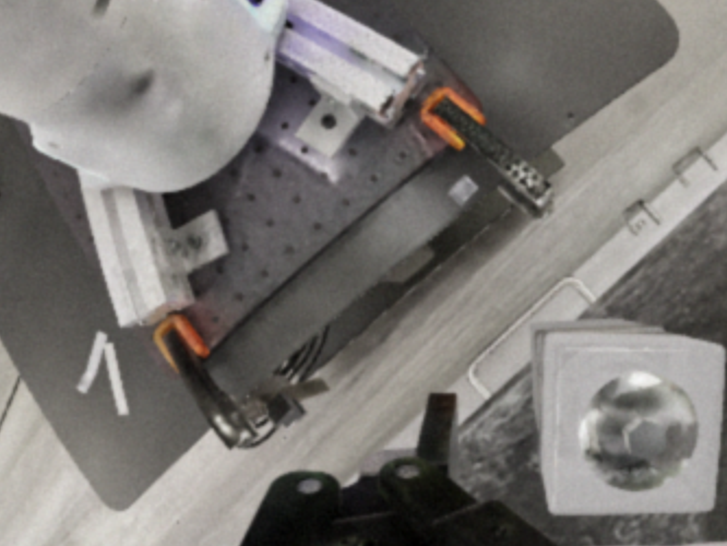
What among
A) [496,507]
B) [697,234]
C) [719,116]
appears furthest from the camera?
[719,116]

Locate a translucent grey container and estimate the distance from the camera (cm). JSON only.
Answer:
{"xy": [664, 405], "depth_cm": 13.0}

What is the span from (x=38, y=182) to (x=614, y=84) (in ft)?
1.603

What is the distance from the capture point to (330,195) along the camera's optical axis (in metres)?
0.427

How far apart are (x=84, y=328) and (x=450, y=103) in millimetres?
345

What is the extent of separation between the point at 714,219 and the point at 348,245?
0.250 meters

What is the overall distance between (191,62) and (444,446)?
265 mm

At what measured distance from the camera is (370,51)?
37.9 cm

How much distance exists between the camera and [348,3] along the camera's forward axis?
43.3 centimetres

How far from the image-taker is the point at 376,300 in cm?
109.7

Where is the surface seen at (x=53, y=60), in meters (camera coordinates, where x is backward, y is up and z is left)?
(-0.232, 0.092, 0.137)

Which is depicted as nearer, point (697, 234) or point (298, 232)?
point (697, 234)

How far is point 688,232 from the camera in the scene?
0.269 m

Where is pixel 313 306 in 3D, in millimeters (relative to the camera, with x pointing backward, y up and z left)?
(-439, -24, 36)

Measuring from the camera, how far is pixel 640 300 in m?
0.274

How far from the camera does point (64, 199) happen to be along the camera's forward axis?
1.574ft

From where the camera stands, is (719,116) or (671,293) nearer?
(671,293)

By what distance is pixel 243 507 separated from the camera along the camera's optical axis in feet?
4.098
